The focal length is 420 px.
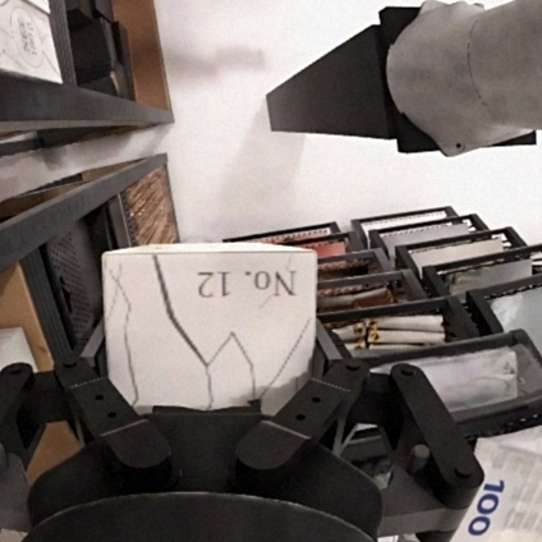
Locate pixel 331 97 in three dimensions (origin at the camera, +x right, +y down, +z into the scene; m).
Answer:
(0.106, -0.286, 0.647)

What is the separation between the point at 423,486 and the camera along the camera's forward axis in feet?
0.30

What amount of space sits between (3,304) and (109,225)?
14.76 inches

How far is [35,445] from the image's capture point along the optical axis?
0.11 metres

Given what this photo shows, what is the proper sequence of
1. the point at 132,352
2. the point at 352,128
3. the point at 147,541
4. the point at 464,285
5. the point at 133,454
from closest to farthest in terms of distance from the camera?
1. the point at 147,541
2. the point at 133,454
3. the point at 132,352
4. the point at 352,128
5. the point at 464,285

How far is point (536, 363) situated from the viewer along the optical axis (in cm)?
51.2

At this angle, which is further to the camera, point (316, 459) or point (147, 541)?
point (316, 459)

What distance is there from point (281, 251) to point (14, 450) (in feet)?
0.36

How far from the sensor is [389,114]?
452 mm

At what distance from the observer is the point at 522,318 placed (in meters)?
0.76

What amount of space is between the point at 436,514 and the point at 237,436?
0.06 metres

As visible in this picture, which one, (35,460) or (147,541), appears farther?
(35,460)

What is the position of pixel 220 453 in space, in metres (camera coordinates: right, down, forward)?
(-0.011, 0.045, 0.094)

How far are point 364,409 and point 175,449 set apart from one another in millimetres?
67

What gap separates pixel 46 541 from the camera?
45 millimetres

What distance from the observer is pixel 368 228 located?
4.877 ft

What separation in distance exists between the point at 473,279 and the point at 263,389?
983 millimetres

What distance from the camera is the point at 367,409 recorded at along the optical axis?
13.2 cm

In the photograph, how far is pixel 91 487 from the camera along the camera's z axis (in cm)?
7.8

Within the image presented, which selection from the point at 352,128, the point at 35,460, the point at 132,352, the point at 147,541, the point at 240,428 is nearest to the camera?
the point at 147,541

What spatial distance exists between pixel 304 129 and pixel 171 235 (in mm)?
741

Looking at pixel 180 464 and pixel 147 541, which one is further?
pixel 180 464

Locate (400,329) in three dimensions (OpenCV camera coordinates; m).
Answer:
(0.244, 0.107, 0.749)
